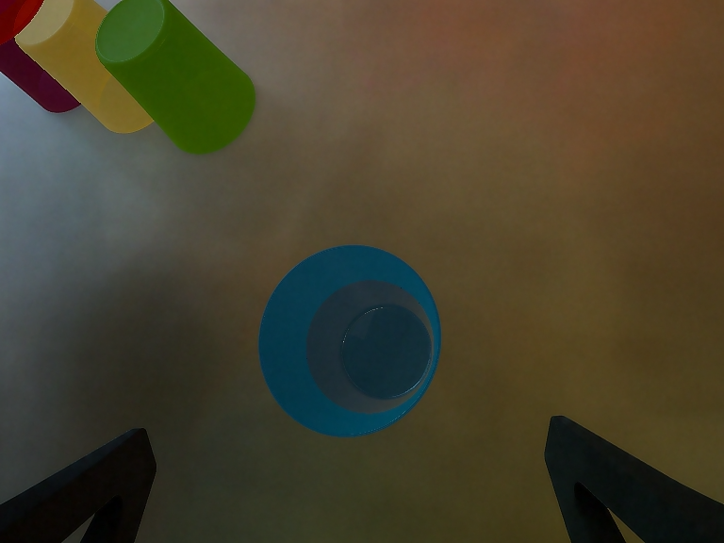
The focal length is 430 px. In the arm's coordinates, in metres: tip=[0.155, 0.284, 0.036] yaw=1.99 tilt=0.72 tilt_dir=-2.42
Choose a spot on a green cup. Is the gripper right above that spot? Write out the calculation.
Green cup: at (208, 87)
Going straight down, the gripper lands at: (394, 422)
Gap right in the image ≈ -0.125 m
Gap up in the image ≈ 0.210 m
Image right, in the arm's axes = (cos(yaw), sin(yaw)) = (cos(1.99), sin(1.99)) = (-0.407, 0.913)
Image up, in the arm's axes = (-sin(yaw), cos(yaw)) = (-0.913, -0.407)
Move = gap right × image right + gap up × image up = -0.125 × (-0.407, 0.913) + 0.210 × (-0.913, -0.407) = (-0.141, -0.200) m
Goal = tip + move = (0.155, 0.284) + (-0.141, -0.200) = (0.014, 0.084) m
Distance to move = √((-0.141)² + (-0.200)²) = 0.245 m
Lined up (within 0.02 m)? 0.245 ≥ 0.02, so no
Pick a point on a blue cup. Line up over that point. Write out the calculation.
Blue cup: at (351, 303)
Going straight down, the gripper lands at: (394, 422)
Gap right in the image ≈ -0.028 m
Gap up in the image ≈ 0.055 m
Image right, in the arm's axes = (cos(yaw), sin(yaw)) = (cos(1.99), sin(1.99)) = (-0.407, 0.913)
Image up, in the arm's axes = (-sin(yaw), cos(yaw)) = (-0.913, -0.407)
Move = gap right × image right + gap up × image up = -0.028 × (-0.407, 0.913) + 0.055 × (-0.913, -0.407) = (-0.039, -0.048) m
Goal = tip + move = (0.155, 0.284) + (-0.039, -0.048) = (0.116, 0.236) m
Distance to move = √((-0.039)² + (-0.048)²) = 0.062 m
Already lined up (within 0.02 m)? 0.062 ≥ 0.02, so no
